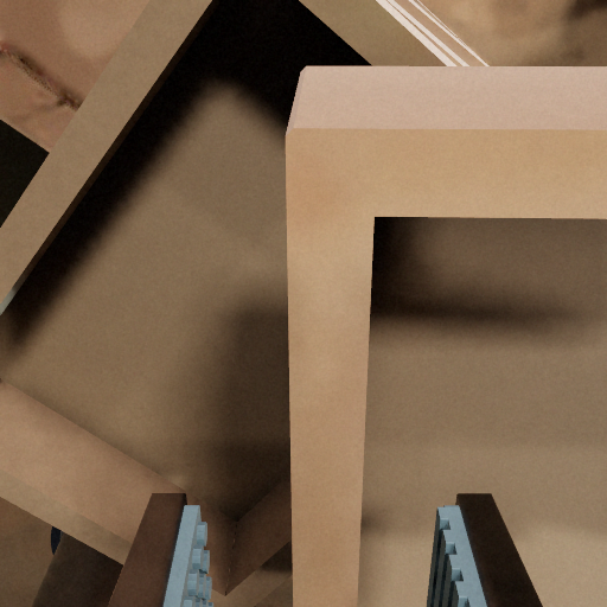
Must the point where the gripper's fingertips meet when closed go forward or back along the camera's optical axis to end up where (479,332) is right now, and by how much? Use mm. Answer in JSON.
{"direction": "forward", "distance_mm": 24}

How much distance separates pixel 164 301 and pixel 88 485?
6.6cm

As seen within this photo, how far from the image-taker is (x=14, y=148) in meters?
1.262

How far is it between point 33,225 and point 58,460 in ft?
0.294

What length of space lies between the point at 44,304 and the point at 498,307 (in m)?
0.152

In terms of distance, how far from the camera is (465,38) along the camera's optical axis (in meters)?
0.414

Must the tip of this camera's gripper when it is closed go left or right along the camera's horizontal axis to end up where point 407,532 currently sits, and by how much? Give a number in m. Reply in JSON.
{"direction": "right", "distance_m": 0.019}

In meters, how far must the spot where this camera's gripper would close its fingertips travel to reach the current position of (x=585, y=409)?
0.062

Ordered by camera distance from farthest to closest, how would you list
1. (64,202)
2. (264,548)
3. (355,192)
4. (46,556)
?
(46,556) → (264,548) → (64,202) → (355,192)

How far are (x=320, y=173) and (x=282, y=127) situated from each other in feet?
0.389

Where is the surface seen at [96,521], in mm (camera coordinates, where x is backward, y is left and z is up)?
(-223, 65, -68)

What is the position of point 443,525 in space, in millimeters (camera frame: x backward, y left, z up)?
(-96, -19, -30)

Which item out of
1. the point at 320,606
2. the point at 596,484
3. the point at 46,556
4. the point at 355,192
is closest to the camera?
the point at 355,192

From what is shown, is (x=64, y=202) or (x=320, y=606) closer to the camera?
(x=320, y=606)

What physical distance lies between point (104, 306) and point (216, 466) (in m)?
0.071

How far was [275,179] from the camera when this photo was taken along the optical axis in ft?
0.659

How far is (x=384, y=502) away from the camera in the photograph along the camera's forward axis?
14.6cm

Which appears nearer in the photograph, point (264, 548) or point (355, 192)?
point (355, 192)

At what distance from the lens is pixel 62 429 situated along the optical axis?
240 millimetres

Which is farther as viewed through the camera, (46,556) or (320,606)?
(46,556)

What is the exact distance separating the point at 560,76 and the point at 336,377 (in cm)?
5.5

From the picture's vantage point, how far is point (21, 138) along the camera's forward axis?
1.252 metres

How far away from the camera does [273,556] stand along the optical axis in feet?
0.742

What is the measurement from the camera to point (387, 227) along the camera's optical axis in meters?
0.118

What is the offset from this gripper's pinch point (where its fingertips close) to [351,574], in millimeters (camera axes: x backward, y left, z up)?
(-7, -5, -3)

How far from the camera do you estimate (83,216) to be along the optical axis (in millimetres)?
208

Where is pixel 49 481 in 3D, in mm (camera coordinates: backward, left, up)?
(-221, 79, -55)
